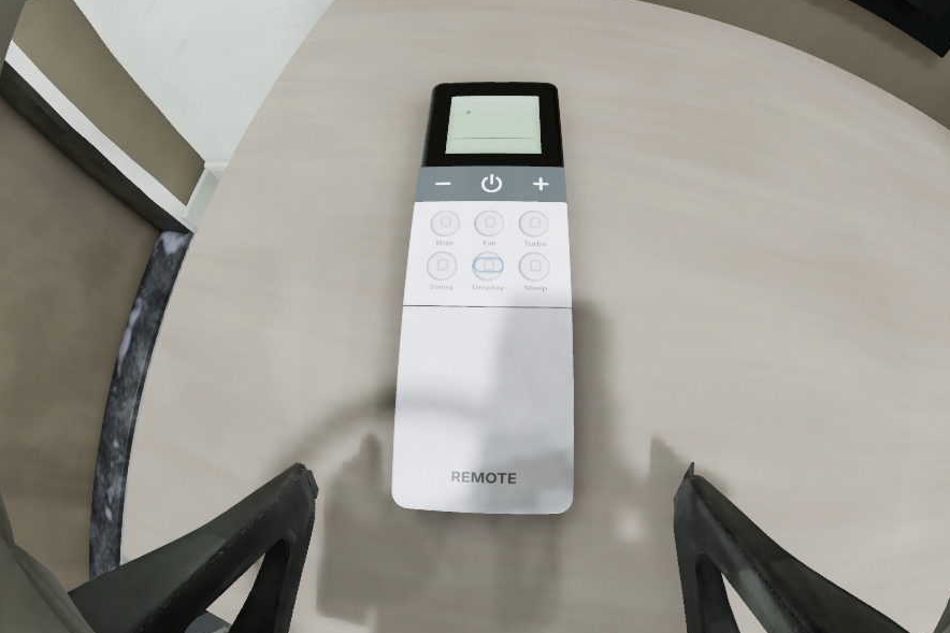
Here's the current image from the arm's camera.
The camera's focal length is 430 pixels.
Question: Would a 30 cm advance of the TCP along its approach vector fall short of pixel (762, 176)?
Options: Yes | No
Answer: No

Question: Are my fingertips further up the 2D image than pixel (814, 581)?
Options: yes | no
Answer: yes

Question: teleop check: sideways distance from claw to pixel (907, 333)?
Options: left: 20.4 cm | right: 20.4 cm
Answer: right: 20.4 cm

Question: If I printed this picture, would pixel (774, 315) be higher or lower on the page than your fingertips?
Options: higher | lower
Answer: higher

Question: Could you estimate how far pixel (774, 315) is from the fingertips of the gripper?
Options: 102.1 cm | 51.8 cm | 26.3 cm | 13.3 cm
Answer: 13.3 cm

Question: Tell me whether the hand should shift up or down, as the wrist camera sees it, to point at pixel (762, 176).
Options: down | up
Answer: up

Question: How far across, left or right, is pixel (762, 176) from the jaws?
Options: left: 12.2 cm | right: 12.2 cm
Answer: right: 12.2 cm

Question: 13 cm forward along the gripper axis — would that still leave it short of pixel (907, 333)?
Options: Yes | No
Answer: No

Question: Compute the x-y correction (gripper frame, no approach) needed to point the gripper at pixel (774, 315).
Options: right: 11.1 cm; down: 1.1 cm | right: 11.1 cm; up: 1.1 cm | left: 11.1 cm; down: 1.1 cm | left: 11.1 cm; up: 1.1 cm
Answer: right: 11.1 cm; up: 1.1 cm

